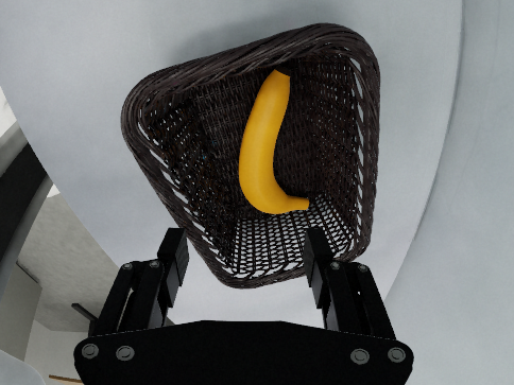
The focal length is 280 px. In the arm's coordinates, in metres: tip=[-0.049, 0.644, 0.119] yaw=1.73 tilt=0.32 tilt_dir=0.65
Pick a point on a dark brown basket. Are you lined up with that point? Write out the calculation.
Dark brown basket: at (223, 94)
Going straight down, the gripper lands at: (219, 89)
Offset right in the image ≈ 0.004 m
Offset up in the image ≈ -0.009 m
Image right, in the arm's axes = (cos(yaw), sin(yaw)) = (cos(1.73), sin(1.73)) = (-0.159, 0.987)
Image up, in the arm's axes = (-sin(yaw), cos(yaw)) = (-0.987, -0.159)
Move = offset right × image right + offset up × image up = 0.004 × (-0.159, 0.987) + (-0.009) × (-0.987, -0.159) = (0.008, 0.005) m
Goal = tip + move = (-0.049, 0.644) + (0.008, 0.005) = (-0.041, 0.649) m
Distance to move = √(0.008² + 0.005²) = 0.009 m
Lined up (within 0.02 m)? 0.009 < 0.02, so yes
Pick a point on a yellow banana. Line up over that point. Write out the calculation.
Yellow banana: at (269, 123)
Going straight down, the gripper lands at: (219, 89)
Offset right in the image ≈ 0.046 m
Offset up in the image ≈ -0.029 m
Image right, in the arm's axes = (cos(yaw), sin(yaw)) = (cos(1.73), sin(1.73)) = (-0.159, 0.987)
Image up, in the arm's axes = (-sin(yaw), cos(yaw)) = (-0.987, -0.159)
Move = offset right × image right + offset up × image up = 0.046 × (-0.159, 0.987) + (-0.029) × (-0.987, -0.159) = (0.021, 0.050) m
Goal = tip + move = (-0.049, 0.644) + (0.021, 0.050) = (-0.028, 0.694) m
Distance to move = √(0.021² + 0.050²) = 0.054 m
Lined up already (within 0.02 m)? 0.054 ≥ 0.02, so no
